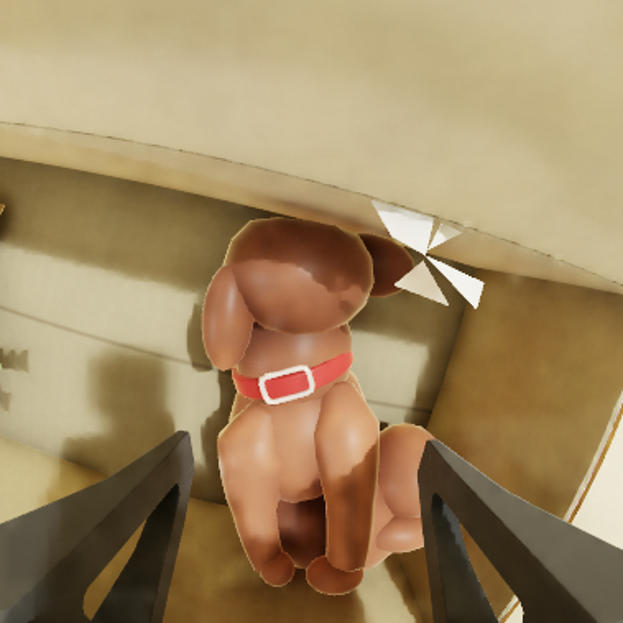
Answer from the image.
sideways and up-down fingertip shift to the brown dog figurine seen at <268, 319>:
Left: 1 cm, up: 3 cm.
tool tip to the spot at <372, 370>:
8 cm.
TCP lateral offset to the spot at <117, 337>:
Left: 8 cm.
fingertips → the spot at <212, 203>:
11 cm.
forward distance from the jaw tips along the gripper's axis to the brown dog figurine seen at <268, 319>:
2 cm.
